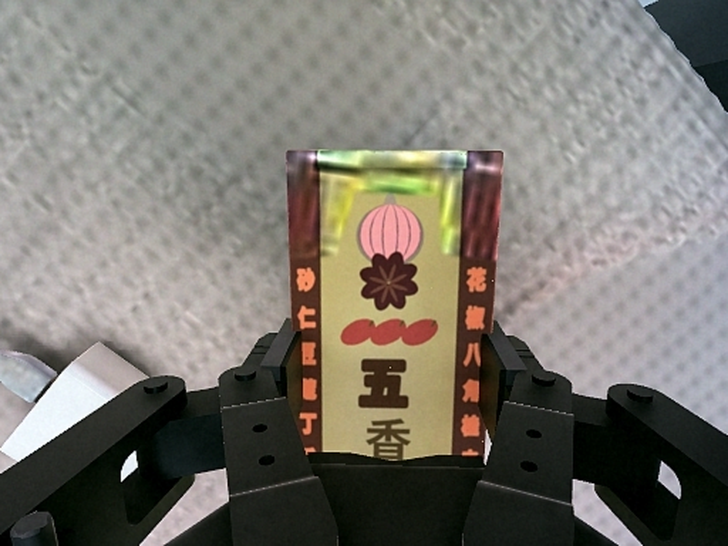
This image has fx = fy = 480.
Tell me if the point at (441, 105) is nearer to the camera than 110 millimetres. (yes/no) No.
Work out how far the point at (225, 245) is from the camera's viewpoint. (in mm) 200 millimetres.
Which is closer to where the photo was taken from, the point at (704, 499) or the point at (613, 290)? The point at (704, 499).
Of the point at (435, 222) and the point at (199, 105), which sits deeper in the scene? The point at (199, 105).
What distance separates the point at (317, 218) from the camera? (in mm) 134 millimetres.
distance the point at (199, 105) and the point at (441, 105)
(in mm) 93 millimetres.
